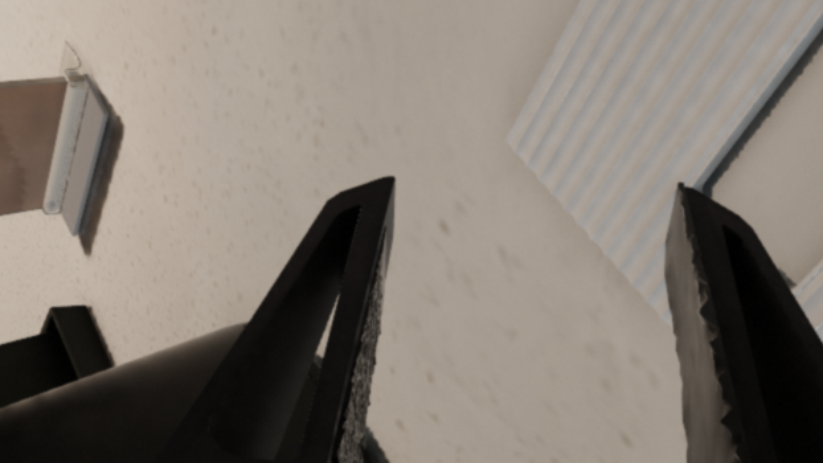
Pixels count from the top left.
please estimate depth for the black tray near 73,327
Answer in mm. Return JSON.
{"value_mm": 491}
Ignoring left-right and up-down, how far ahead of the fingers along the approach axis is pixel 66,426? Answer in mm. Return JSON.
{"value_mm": 75}
